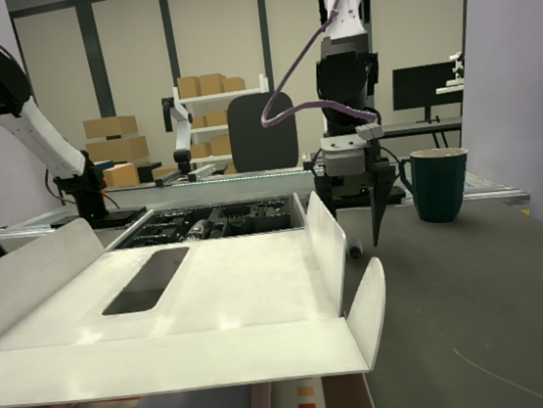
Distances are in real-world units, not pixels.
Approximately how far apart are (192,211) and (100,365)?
0.434 metres

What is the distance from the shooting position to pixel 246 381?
0.178m

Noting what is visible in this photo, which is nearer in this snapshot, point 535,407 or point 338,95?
point 535,407

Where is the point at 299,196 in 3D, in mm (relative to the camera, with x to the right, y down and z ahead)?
(70, -19, 870)

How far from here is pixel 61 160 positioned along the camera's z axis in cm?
68.0

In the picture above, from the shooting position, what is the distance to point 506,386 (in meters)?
0.249

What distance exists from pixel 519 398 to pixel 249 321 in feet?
0.620

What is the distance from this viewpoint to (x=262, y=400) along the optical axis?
0.797 ft

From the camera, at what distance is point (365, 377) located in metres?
0.270

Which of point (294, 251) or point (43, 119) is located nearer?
point (294, 251)

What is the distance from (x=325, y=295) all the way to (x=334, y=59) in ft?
0.960

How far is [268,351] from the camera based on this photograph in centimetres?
20.3

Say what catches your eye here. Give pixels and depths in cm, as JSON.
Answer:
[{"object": "white hair clipper box", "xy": [278, 322], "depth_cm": 23.8}, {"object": "dark green mug", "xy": [440, 194], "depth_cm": 55.7}]

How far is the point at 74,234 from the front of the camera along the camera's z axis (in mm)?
386

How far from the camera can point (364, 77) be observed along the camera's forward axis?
40.8cm

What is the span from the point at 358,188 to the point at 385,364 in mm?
262

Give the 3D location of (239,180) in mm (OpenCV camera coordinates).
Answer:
(-112, -80, 1194)

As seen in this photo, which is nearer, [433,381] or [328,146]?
[433,381]
